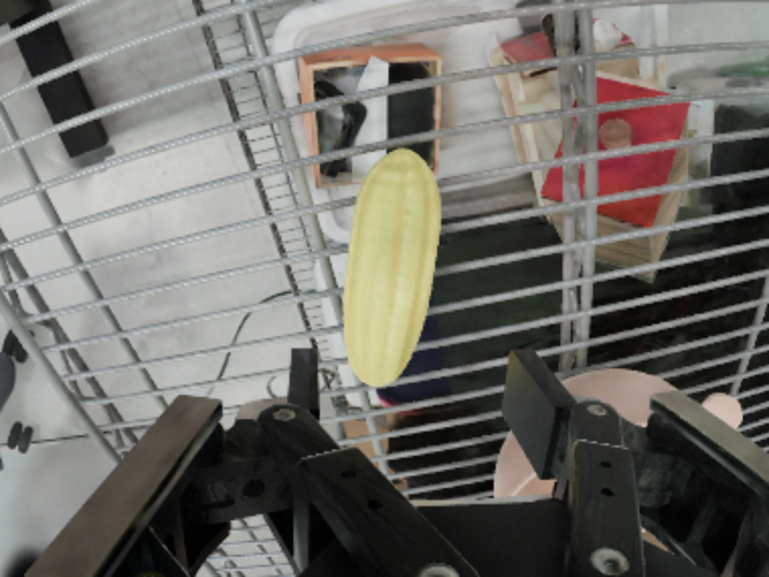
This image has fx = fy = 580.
how wide would u say the yellow corn is
Answer in centimeters. Use a full sentence.
Answer:
The yellow corn measures 3.1 centimetres across.
Which one is more in the foreground, the small orange box at column 428, row 53 or the yellow corn? Use a full sentence.
Answer:
In the depth comparison of the small orange box at column 428, row 53 and the yellow corn, the closer one is the yellow corn.
